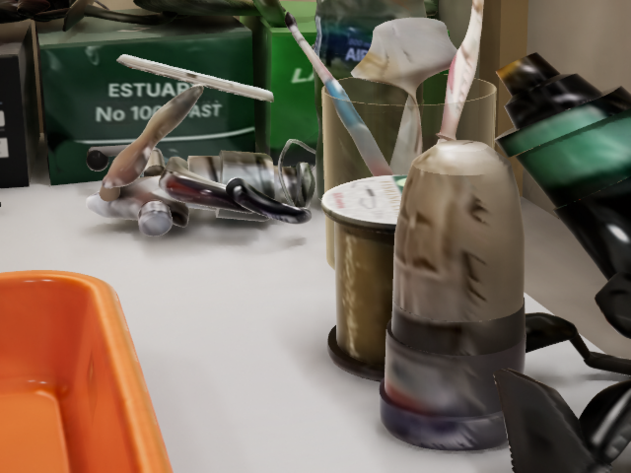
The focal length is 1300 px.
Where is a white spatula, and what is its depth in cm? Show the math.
Position in the image: (425, 49)
Opposite edges: (391, 85), (428, 17)
Span in the image = √((428 − 391)² + (85 − 17)²) = 77 px
Real span ≈ 3.8 cm
Distance from the camera = focal length × real span / span in the image = 1300 × 3.8 / 77 = 64.2 cm
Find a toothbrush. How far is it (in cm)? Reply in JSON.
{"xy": [462, 70], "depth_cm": 63.1}
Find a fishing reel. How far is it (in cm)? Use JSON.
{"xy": [255, 194], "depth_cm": 67.1}
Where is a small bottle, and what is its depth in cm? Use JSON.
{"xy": [433, 363], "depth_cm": 45.1}
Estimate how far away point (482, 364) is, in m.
0.449
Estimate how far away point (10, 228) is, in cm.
72.9
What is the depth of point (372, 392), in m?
0.508
